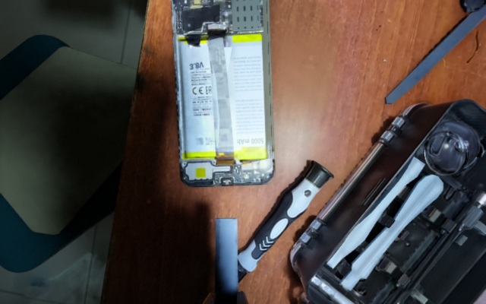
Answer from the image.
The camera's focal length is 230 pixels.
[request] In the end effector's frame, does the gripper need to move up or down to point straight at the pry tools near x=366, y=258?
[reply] Down
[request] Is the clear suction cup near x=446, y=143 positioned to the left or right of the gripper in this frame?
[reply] Right
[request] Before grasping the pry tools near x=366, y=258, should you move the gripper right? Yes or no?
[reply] Yes
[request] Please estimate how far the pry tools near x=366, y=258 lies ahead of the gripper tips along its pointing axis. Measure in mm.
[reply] 35 millimeters
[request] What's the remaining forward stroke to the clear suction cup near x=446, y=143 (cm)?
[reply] 7.0 centimeters
